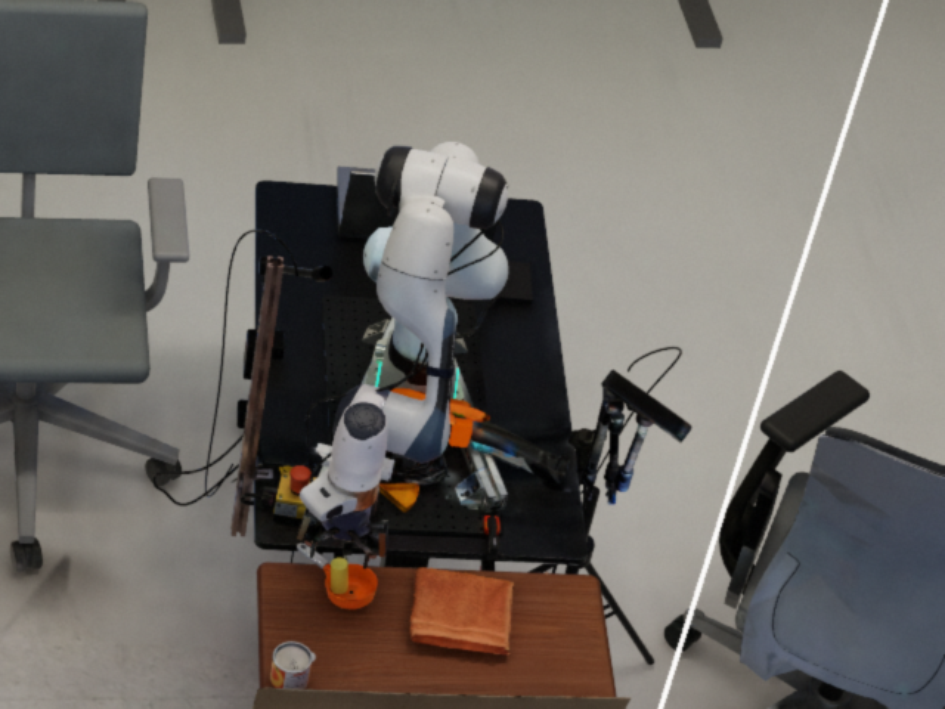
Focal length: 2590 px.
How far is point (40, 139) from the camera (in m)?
5.317
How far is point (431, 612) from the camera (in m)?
4.412
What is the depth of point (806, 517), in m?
4.604
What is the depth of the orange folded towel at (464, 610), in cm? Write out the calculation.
Actual span ≈ 16.9 cm
Edge pixels: (413, 604), (510, 616)
Span in pixels = √((510 - 413)² + (616 - 604)²) = 98 px
Depth = focal length × actual span / span in pixels = 2590 × 16.9 / 98 = 446.6 cm
